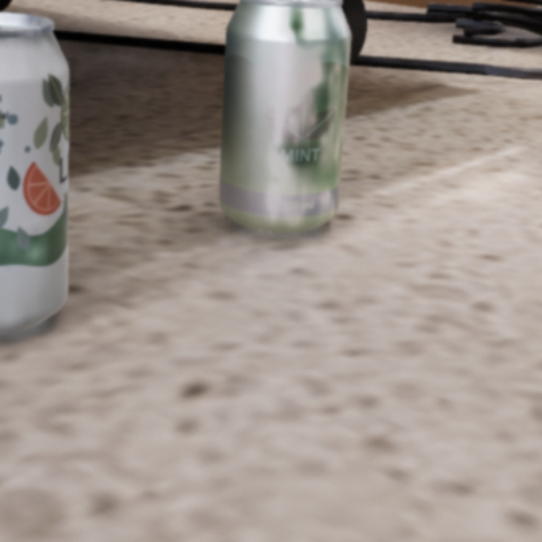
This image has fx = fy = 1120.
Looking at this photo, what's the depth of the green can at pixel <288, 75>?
approx. 56 cm

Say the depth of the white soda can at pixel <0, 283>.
approx. 43 cm

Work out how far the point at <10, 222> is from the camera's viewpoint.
approx. 42 cm

